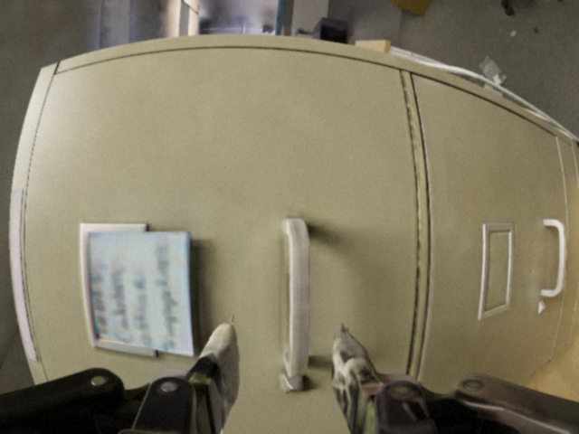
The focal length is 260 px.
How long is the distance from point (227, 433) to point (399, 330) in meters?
0.15

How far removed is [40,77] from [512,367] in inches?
23.14

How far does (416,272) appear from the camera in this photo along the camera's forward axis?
16.8 cm

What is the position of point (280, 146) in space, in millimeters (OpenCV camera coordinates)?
(-6, -44, 158)

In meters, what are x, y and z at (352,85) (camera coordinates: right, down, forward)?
(0.046, -0.097, 0.169)

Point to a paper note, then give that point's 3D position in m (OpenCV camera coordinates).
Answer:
(129, 300), at (-0.100, 0.052, 0.133)

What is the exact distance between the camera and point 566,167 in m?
0.23

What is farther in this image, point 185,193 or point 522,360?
point 522,360

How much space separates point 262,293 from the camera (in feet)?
0.49

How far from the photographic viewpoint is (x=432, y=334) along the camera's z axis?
0.554 ft

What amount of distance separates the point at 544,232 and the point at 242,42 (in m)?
0.38

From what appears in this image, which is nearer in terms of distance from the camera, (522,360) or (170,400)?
(170,400)

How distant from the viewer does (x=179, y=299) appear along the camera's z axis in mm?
137

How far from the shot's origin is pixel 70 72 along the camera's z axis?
0.14 meters

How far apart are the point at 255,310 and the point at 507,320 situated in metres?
0.26

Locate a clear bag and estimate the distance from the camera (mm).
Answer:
(492, 67), 1097 mm

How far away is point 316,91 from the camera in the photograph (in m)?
0.16

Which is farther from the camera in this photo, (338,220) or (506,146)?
(506,146)

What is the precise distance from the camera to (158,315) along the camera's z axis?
0.14 m
